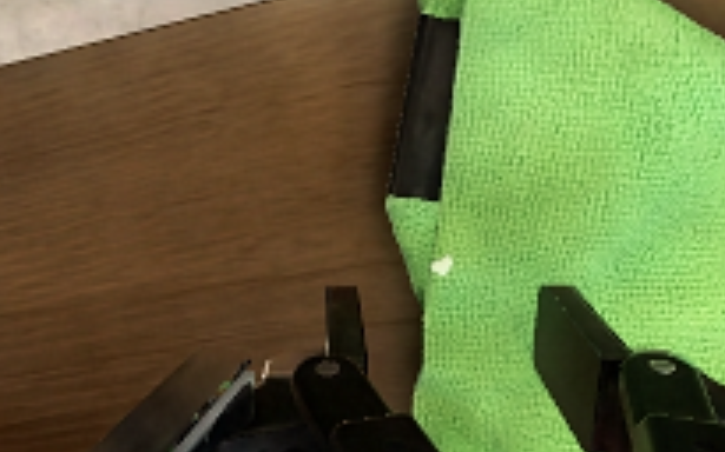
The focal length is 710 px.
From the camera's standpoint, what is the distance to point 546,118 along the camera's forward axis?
7.30 inches

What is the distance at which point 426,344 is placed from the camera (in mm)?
208

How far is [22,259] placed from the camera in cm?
20.3

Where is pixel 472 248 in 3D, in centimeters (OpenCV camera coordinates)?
(2.9, 0.6, 19.7)

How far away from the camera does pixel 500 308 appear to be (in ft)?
0.676

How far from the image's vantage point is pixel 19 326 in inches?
8.21

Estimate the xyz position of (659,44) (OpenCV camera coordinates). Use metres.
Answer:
(0.070, -0.044, 0.179)

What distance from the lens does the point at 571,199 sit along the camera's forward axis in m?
0.190

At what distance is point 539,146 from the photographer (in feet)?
0.616

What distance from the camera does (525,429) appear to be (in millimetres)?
223

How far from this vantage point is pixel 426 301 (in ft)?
0.670

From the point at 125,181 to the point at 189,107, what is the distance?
2.9cm

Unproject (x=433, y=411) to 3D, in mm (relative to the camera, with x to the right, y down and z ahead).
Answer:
(20, 57, 219)
